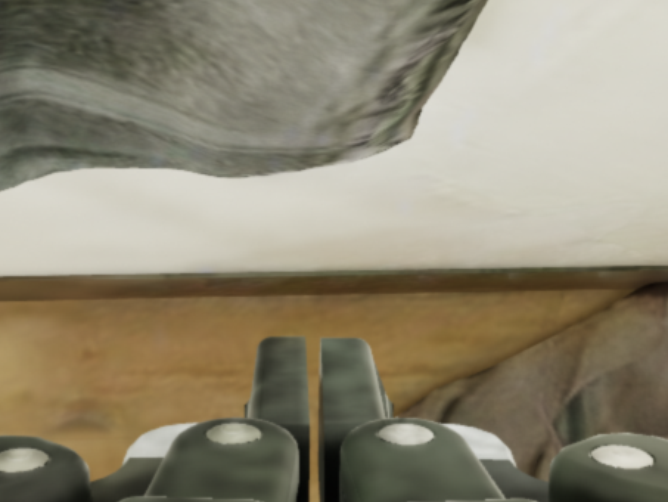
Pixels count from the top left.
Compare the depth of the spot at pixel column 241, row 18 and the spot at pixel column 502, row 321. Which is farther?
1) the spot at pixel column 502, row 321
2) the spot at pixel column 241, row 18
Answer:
1
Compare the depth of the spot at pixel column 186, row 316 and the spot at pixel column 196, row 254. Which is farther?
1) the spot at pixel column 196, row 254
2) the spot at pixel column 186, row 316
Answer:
2
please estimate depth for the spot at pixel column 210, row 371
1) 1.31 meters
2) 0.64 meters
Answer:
1
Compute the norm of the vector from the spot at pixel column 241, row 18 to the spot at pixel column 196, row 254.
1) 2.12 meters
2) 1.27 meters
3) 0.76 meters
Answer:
3
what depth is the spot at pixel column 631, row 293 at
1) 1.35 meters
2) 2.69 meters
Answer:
1
